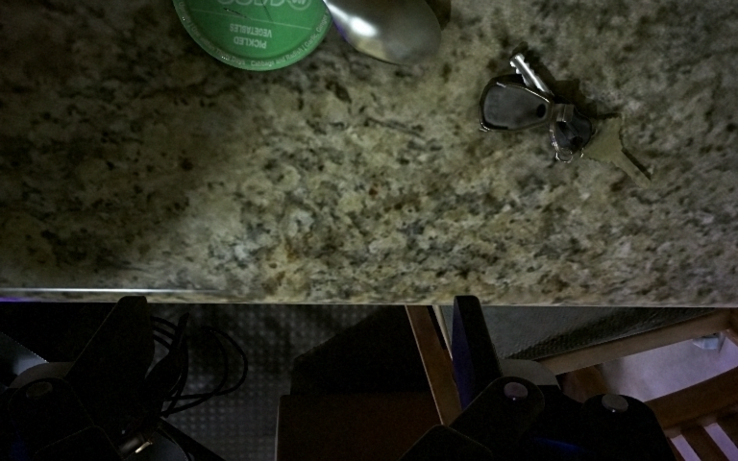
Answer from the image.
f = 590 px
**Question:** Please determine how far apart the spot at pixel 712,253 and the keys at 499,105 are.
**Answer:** 0.171 metres

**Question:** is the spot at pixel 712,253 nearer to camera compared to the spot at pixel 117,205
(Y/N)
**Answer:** N

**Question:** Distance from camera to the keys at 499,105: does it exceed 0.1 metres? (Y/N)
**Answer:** Y

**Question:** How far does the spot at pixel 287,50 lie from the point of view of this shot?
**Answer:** 0.263 metres

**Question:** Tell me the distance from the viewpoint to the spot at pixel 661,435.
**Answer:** 0.111 metres

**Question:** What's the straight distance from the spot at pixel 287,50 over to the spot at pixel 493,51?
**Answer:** 0.101 metres

